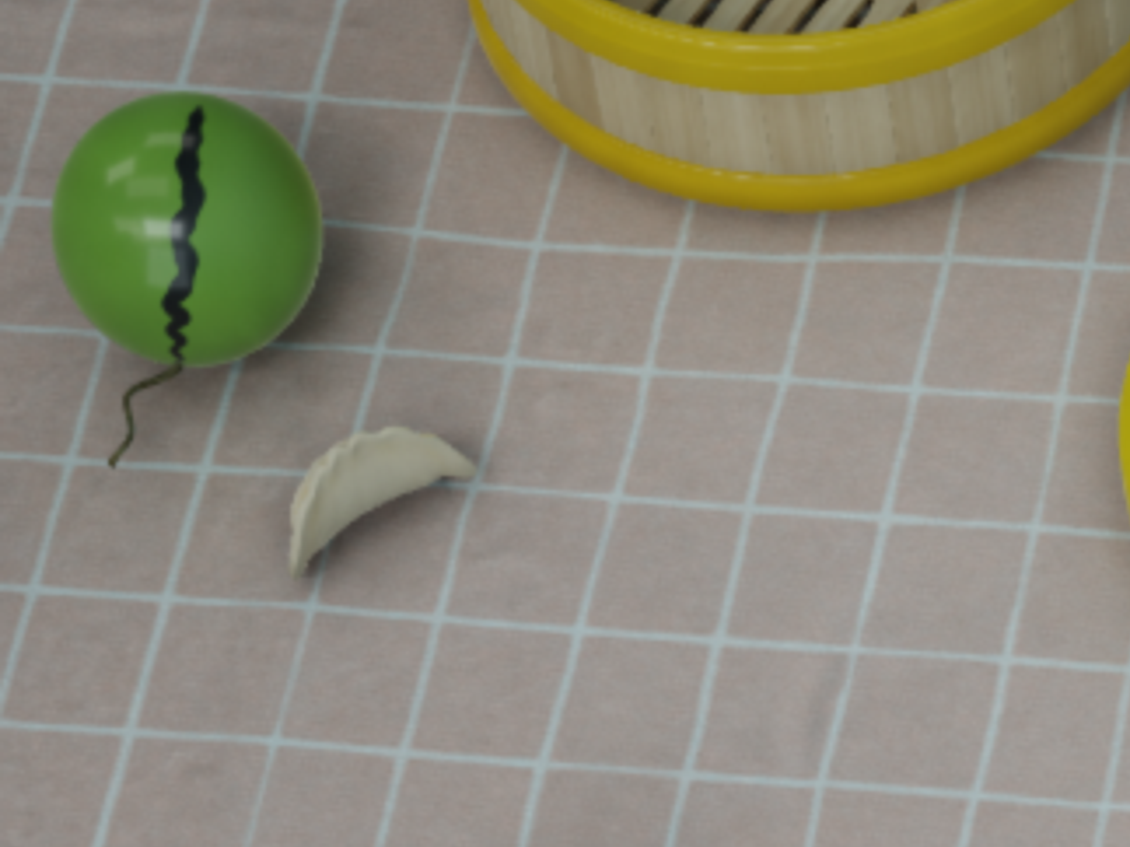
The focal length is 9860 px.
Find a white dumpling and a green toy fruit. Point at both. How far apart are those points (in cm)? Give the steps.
White dumpling: pixel (369, 481), depth ≈ 272.6 cm
Green toy fruit: pixel (204, 176), depth ≈ 273.0 cm
Difference in the image plane ≈ 9.6 cm
Depth difference = 273.0 − 272.6 = 0.4 cm
Total distance = √(difference in the image plane² + depth difference²) = √(9.6² + 0.4²) = 9.6 cm
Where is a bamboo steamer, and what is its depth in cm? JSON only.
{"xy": [869, 96], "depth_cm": 277.0}
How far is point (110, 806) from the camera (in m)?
2.684
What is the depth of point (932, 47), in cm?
275.9
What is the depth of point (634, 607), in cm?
271.7
